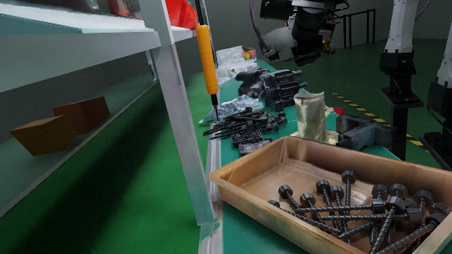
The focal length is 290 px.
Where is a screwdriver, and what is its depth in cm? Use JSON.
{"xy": [210, 67], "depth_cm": 77.5}
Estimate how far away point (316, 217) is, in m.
0.496
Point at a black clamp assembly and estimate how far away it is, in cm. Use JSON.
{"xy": [365, 134], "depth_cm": 68.9}
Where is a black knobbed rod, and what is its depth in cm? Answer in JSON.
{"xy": [399, 204], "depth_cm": 43.2}
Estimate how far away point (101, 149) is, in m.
1.177
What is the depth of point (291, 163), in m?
0.713
